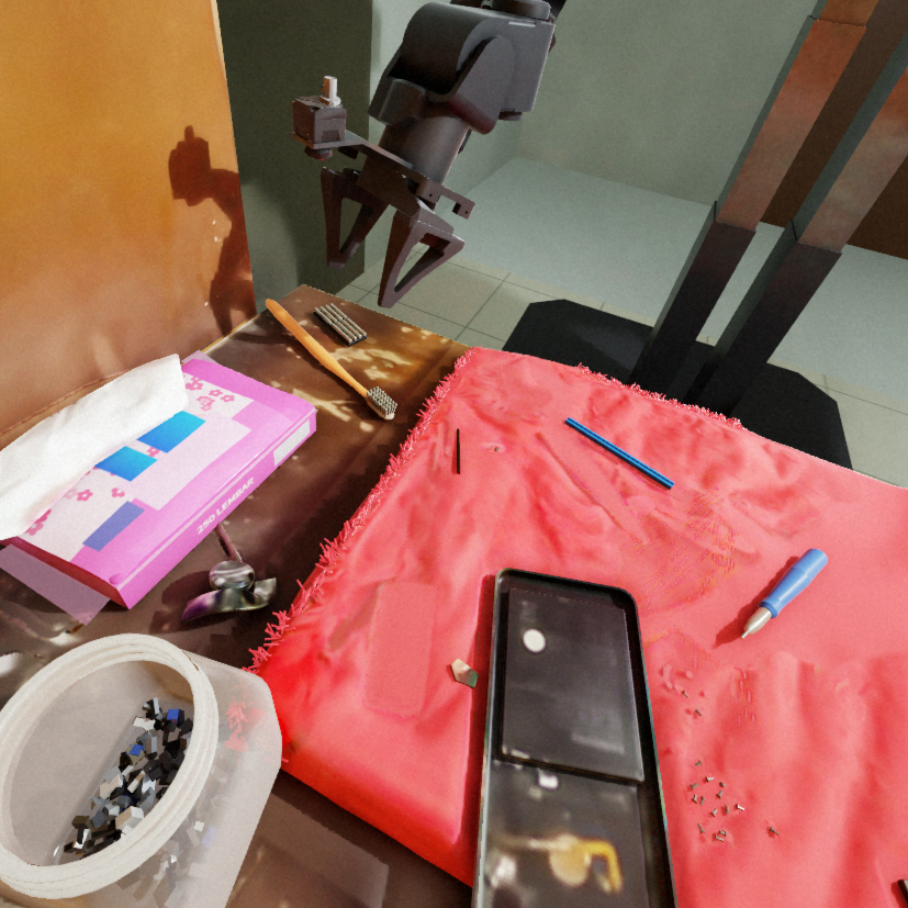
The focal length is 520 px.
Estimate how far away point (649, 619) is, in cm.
28.8
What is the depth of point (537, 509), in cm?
33.1
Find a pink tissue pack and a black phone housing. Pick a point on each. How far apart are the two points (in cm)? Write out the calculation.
Pink tissue pack: pixel (90, 471), depth ≈ 30.0 cm
Black phone housing: pixel (600, 781), depth ≈ 22.7 cm
Difference in the image plane ≈ 29.6 cm
Depth difference = 30.0 - 22.7 = 7.3 cm
Total distance = sqrt(difference in the image plane^2 + depth difference^2) = sqrt(29.6^2 + 7.3^2) = 30.5 cm
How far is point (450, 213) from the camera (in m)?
2.070
